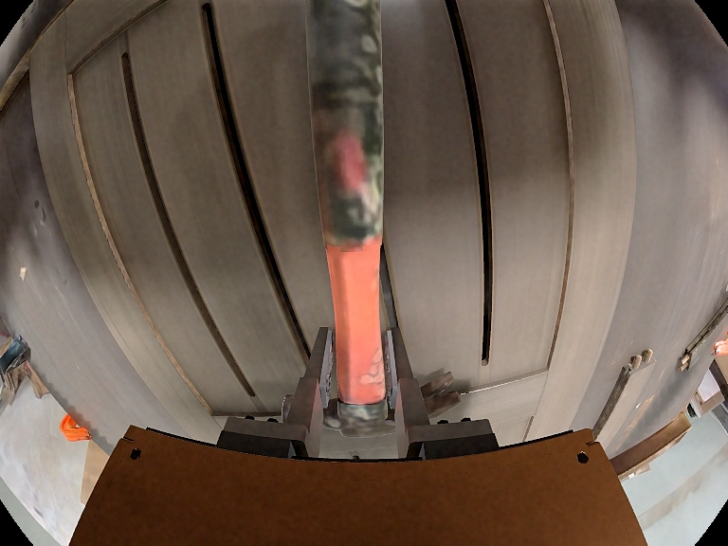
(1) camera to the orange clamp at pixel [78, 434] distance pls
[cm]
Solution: 30.4
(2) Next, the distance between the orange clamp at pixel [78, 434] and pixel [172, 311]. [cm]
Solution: 50.9
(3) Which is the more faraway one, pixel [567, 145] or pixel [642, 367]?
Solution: pixel [642, 367]
